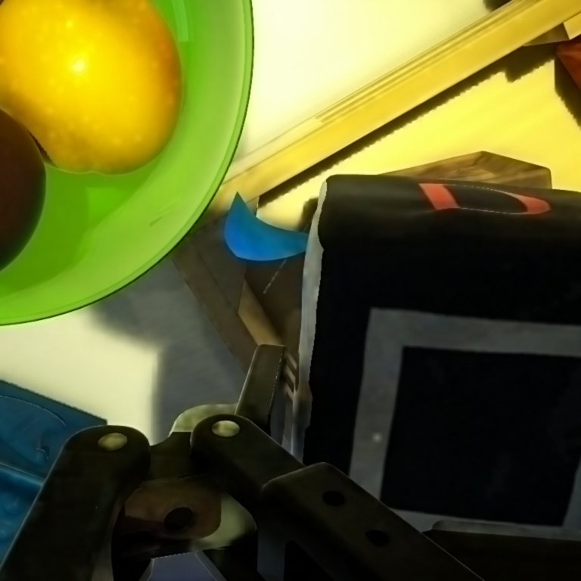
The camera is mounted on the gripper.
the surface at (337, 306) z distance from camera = 13.0 cm
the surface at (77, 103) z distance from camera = 18.4 cm
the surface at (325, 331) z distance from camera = 13.2 cm
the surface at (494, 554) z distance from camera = 9.2 cm
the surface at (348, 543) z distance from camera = 8.3 cm
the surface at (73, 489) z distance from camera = 9.9 cm
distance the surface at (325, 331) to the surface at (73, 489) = 5.6 cm
